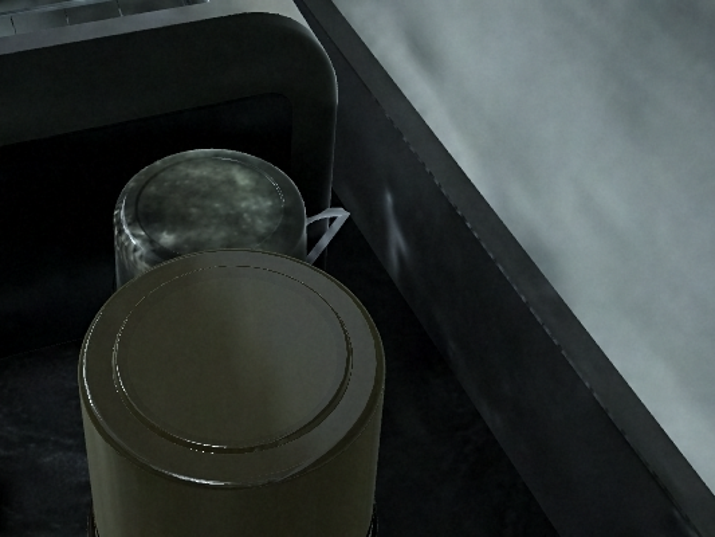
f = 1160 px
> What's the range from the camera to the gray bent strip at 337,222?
Close to 25.3 in.
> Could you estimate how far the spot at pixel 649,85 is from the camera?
I'd estimate 17.6 in.
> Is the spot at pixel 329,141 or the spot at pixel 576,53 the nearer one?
The spot at pixel 576,53, by the look of it.
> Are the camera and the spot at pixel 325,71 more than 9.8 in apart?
yes
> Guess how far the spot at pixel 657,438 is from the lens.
It's 19.7 in away.
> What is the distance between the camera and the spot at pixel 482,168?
It's about 23.3 in away.
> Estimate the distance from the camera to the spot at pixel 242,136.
Somewhere near 22.2 in.
